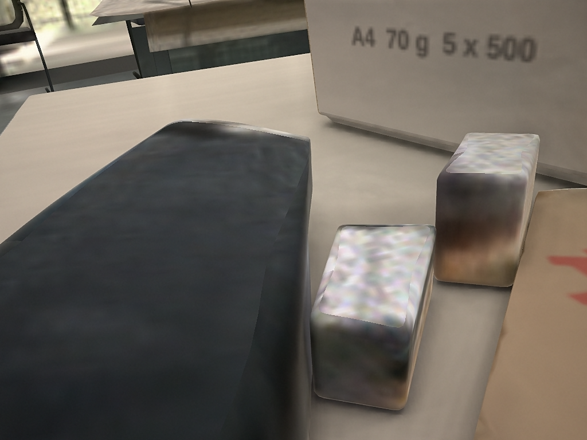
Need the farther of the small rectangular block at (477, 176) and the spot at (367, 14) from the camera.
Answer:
The spot at (367, 14)
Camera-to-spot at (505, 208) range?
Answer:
About 17.8 centimeters
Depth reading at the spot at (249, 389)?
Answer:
About 10.7 centimeters
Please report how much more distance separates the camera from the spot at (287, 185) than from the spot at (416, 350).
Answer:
About 3.9 centimeters
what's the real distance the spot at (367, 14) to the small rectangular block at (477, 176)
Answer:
About 17.3 centimeters
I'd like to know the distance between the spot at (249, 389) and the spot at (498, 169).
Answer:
About 12.1 centimeters
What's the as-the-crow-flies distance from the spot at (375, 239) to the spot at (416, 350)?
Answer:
About 3.7 centimeters
